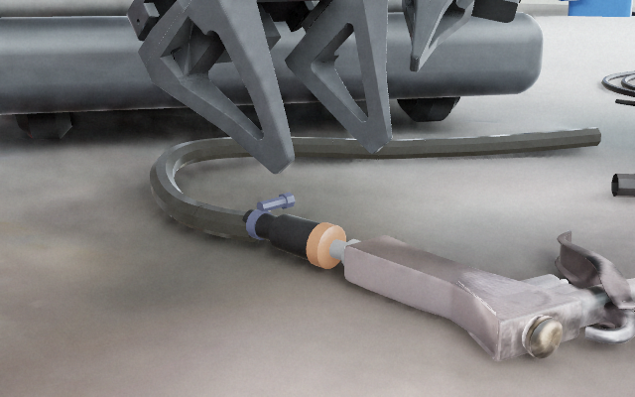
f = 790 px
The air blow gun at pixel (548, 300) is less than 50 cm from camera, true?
Yes

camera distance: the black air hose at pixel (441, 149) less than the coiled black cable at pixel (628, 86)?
Yes

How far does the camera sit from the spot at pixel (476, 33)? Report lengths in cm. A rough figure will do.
63 cm

